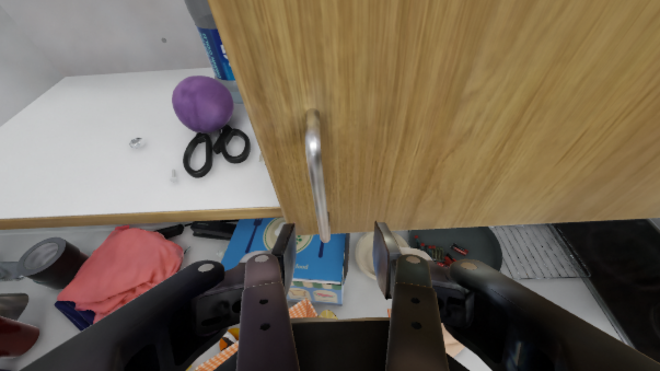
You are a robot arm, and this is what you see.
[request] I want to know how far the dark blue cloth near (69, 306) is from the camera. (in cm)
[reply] About 70.2cm.
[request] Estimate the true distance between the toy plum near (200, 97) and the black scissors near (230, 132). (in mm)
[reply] About 51mm.
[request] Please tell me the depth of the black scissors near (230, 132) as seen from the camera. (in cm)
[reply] It's roughly 32.0cm from the lens.
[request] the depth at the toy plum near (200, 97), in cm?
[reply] I'd estimate 28.8cm.
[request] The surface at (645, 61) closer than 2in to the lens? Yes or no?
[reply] No
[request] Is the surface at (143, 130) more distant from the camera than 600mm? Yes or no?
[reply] No
